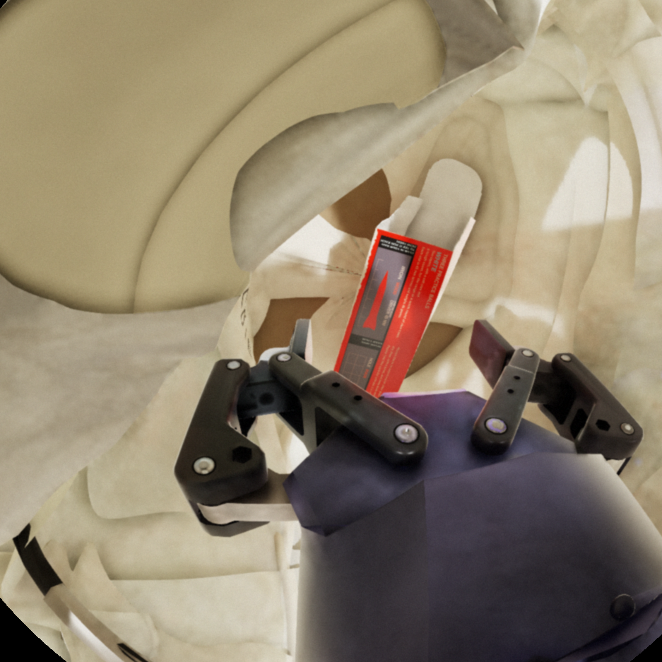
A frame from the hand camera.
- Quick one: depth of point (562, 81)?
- 9.6 centimetres
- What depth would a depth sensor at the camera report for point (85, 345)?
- 1.4 centimetres
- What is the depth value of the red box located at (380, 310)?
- 17.8 centimetres
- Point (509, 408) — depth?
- 7.8 centimetres
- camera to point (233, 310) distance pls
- 16.3 centimetres
